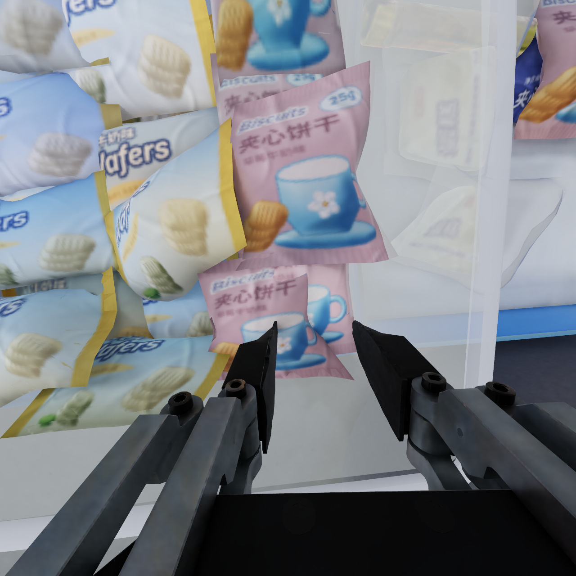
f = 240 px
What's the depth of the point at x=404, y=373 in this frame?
~0.069 m
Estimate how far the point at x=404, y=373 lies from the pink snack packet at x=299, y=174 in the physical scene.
~0.092 m
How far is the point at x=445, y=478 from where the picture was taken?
~0.057 m
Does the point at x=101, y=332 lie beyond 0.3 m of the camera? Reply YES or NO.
NO
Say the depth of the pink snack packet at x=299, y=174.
~0.113 m
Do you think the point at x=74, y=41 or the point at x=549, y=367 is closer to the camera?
The point at x=74, y=41
